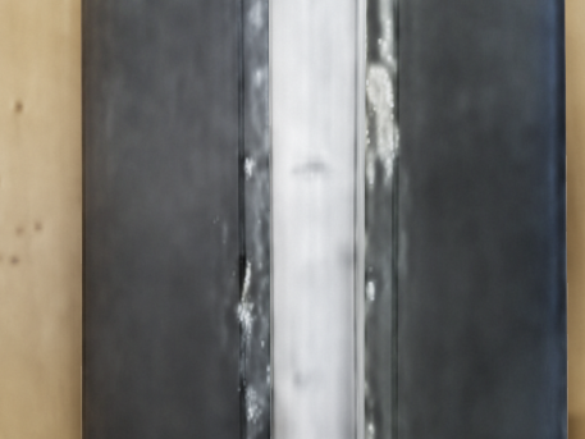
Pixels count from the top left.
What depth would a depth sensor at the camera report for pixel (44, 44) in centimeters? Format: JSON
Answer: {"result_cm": 12.5}
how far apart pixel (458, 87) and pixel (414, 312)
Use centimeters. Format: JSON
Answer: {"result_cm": 3.1}
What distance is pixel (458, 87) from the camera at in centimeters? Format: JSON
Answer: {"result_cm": 10.6}
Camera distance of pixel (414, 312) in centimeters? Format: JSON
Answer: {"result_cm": 10.5}
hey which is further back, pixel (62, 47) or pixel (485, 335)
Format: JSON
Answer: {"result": "pixel (62, 47)"}
